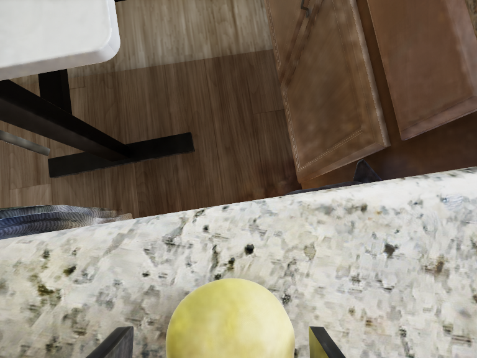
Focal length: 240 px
### Which way is the surface at (445, 124) from the hand, and how far along each of the hand's axes? [inches] A rough figure will do. Return JSON. Count left and down and forward as positive.
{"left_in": -10, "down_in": -7, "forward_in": 6}

### Should the hand be moved left or right to match up with the surface at (416, 319)? Return JSON.
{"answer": "right"}

### As seen by the hand camera, should the hand move up or down to line up on the surface at (28, 50)? Return JSON.
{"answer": "up"}

### remaining fingertip advance to the surface at (416, 319)? [inches] A rough figure will do. Return JSON.
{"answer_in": 1}

### Side of the surface at (28, 50) with respect to the end effector: left or right? Return JSON.
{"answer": "left"}

